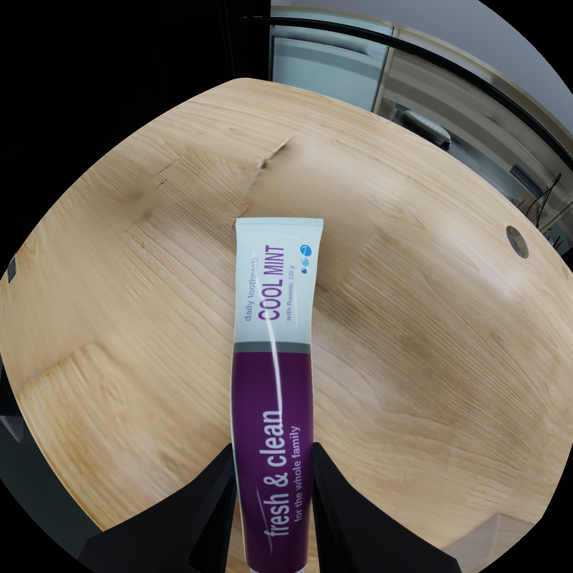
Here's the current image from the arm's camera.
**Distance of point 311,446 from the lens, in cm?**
8.0 centimeters

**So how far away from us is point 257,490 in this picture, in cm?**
6.5 centimeters

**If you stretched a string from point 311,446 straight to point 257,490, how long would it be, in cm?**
2.8 centimeters

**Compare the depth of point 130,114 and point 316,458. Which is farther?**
point 130,114

